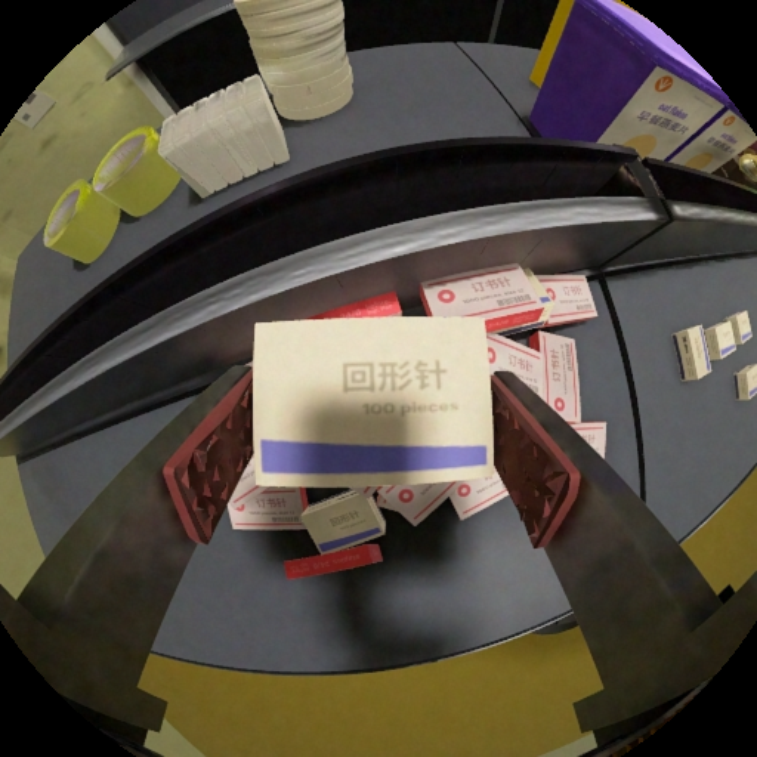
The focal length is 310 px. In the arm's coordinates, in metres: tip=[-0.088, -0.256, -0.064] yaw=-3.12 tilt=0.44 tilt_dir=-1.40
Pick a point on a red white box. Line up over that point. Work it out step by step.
Red white box: at (473, 292)
Where the gripper would land: (375, 401)
Offset right in the image: about 0.053 m
Offset up in the image: about 0.063 m
Image right, in the arm's axes = (cos(yaw), sin(yaw)) = (cos(-3.12), sin(-3.12)) = (-1.000, -0.022)
Image up, in the arm's axes = (-sin(yaw), cos(yaw)) = (0.022, -1.000)
Move = offset right * image right + offset up * image up = 0.053 * (-1.000, -0.022) + 0.063 * (0.022, -1.000) = (-0.052, -0.064) m
Goal = tip + move = (-0.088, -0.256) + (-0.052, -0.064) = (-0.140, -0.320) m
Length of the move = sqrt((-0.052)^2 + (-0.064)^2) = 0.082 m
Lined up before the move (within 0.02 m)? 0.082 >= 0.02, so no
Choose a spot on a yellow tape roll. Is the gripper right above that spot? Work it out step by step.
Yellow tape roll: at (83, 212)
Where the gripper would land: (375, 401)
Offset right in the image: about -0.343 m
Offset up in the image: about 0.196 m
Image right, in the arm's axes = (cos(yaw), sin(yaw)) = (cos(-3.12), sin(-3.12)) = (-1.000, -0.022)
Image up, in the arm's axes = (-sin(yaw), cos(yaw)) = (0.022, -1.000)
Move = offset right * image right + offset up * image up = -0.343 * (-1.000, -0.022) + 0.196 * (0.022, -1.000) = (0.347, -0.188) m
Goal = tip + move = (-0.088, -0.256) + (0.347, -0.188) = (0.259, -0.444) m
Length of the move = sqrt(0.347^2 + (-0.188)^2) = 0.395 m
Lined up (within 0.02 m)? 0.395 >= 0.02, so no
